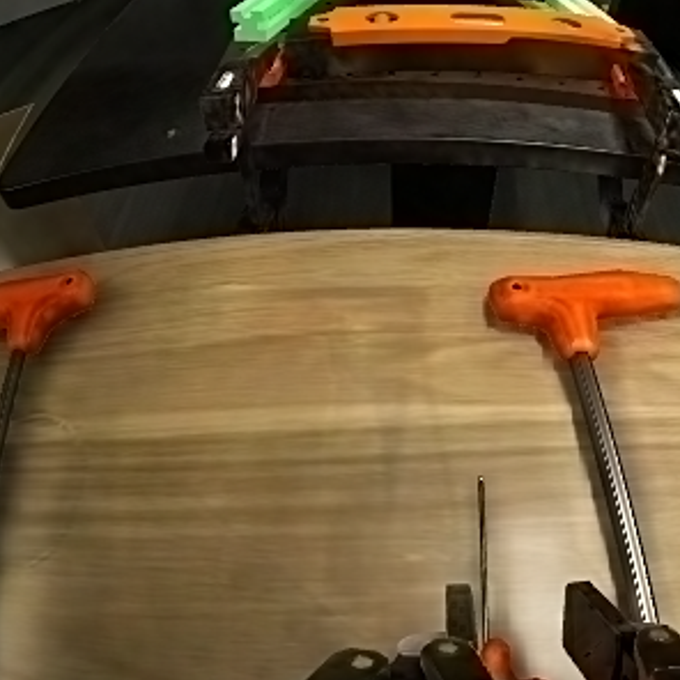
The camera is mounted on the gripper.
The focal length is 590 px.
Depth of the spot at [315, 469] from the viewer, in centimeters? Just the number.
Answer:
23.5
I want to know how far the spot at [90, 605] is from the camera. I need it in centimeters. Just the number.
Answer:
21.1
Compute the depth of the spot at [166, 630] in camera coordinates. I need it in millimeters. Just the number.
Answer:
202
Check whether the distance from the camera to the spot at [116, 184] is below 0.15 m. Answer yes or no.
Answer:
No
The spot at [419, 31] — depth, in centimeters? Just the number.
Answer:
31.2
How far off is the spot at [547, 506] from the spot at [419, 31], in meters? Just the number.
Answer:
0.269
